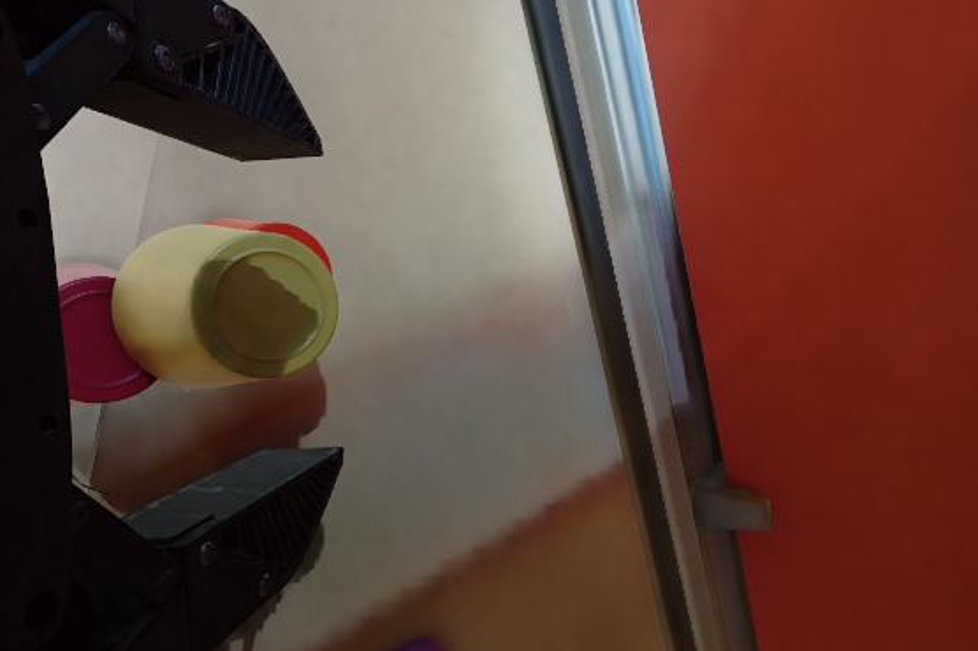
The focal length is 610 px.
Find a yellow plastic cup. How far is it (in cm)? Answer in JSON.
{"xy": [204, 333], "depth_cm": 20.7}
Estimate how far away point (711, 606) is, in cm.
64.4
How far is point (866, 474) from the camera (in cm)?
49.5
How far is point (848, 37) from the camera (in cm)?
40.1
